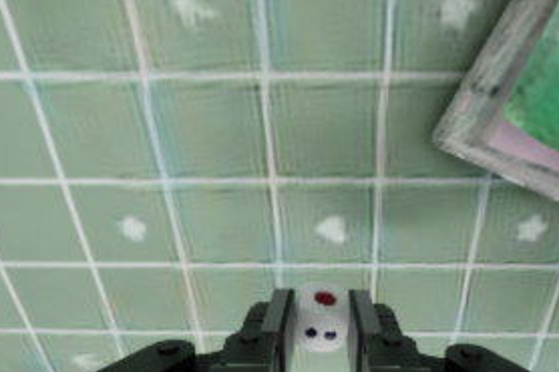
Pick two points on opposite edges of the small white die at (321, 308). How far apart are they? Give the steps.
True span ≈ 2.3 cm
Edge pixels: (321, 282), (321, 351)
Span in pixels = 351 - 282 = 69 px
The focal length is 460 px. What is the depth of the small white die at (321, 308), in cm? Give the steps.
Distance = focal length × true span / span in pixels = 460 × 2.3 / 69 = 15.3 cm
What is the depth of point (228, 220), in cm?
22.4
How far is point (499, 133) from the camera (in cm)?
18.0
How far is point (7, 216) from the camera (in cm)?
22.4
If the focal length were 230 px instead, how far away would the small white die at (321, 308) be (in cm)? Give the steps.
Distance = focal length × true span / span in pixels = 230 × 2.3 / 69 = 7.7 cm
